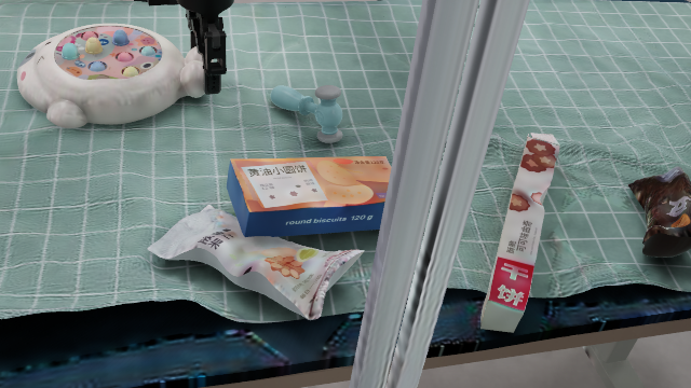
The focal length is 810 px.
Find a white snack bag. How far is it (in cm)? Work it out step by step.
Location: (273, 259)
Opposite edges: (165, 234), (333, 284)
Span in pixels = √((333 − 165)² + (284 − 234)²) = 175 px
Physical span ≈ 19.9 cm
Distance = focal length × physical span ÷ span in pixels = 810 × 19.9 ÷ 175 = 92.1 cm
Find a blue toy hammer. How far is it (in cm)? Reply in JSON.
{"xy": [327, 110], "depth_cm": 105.8}
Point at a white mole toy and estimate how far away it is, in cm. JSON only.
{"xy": [116, 63], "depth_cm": 109.0}
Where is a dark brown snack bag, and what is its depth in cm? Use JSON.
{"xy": [675, 193], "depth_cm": 101.6}
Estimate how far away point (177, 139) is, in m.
1.06
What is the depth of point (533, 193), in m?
1.00
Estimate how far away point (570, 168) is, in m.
1.11
